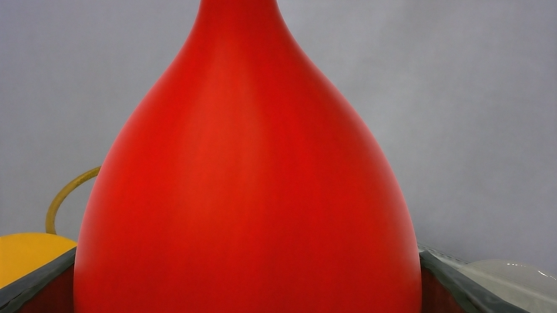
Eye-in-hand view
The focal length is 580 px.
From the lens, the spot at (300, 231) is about 0.092 meters away.
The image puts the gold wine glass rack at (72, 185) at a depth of 0.293 meters.
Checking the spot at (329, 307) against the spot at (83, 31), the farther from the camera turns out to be the spot at (83, 31).
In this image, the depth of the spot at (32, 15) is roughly 0.412 meters.
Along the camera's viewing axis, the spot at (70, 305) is 0.127 meters out.
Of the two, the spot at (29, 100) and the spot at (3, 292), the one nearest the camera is the spot at (3, 292).
